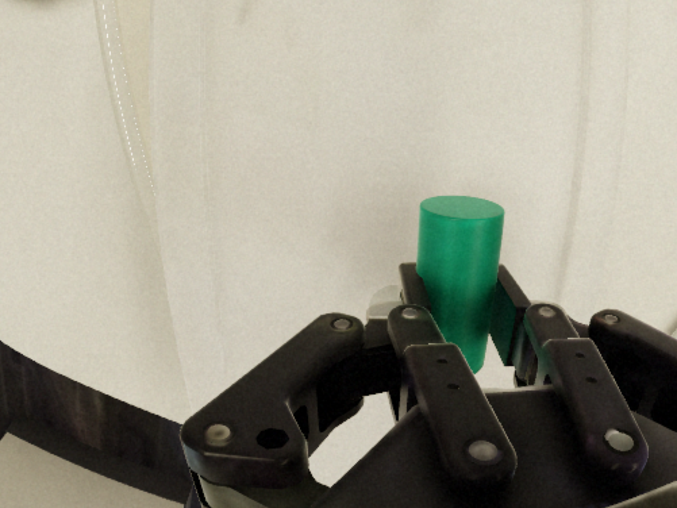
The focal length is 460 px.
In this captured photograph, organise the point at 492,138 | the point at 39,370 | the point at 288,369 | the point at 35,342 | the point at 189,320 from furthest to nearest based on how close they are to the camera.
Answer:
1. the point at 39,370
2. the point at 35,342
3. the point at 189,320
4. the point at 492,138
5. the point at 288,369

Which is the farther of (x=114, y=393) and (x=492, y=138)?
(x=114, y=393)

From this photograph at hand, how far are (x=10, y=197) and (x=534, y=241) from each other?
1.261ft

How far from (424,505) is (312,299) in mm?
139

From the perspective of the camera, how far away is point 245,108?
0.171m

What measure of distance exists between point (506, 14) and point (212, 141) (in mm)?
127

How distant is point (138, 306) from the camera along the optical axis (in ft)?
1.146

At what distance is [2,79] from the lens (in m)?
0.284

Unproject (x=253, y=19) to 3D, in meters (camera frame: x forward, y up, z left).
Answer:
(0.158, 0.088, 0.033)

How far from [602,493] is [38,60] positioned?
395mm

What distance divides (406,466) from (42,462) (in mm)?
1714

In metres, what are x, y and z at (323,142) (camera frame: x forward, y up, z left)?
(0.176, 0.043, 0.006)

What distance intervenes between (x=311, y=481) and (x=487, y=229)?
9.0 cm

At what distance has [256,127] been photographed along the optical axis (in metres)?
0.174

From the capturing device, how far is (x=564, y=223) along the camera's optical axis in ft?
0.616

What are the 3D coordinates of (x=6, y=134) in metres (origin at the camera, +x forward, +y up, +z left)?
(0.300, 0.092, 0.270)

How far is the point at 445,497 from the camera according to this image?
67 millimetres

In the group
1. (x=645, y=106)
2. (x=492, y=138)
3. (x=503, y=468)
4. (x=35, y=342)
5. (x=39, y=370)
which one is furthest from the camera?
(x=39, y=370)

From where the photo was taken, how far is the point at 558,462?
0.236ft

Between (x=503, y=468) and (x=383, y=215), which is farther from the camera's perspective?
(x=383, y=215)

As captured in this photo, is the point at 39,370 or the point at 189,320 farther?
the point at 39,370

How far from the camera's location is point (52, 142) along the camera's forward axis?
0.993 feet

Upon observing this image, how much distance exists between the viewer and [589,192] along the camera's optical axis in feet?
0.591
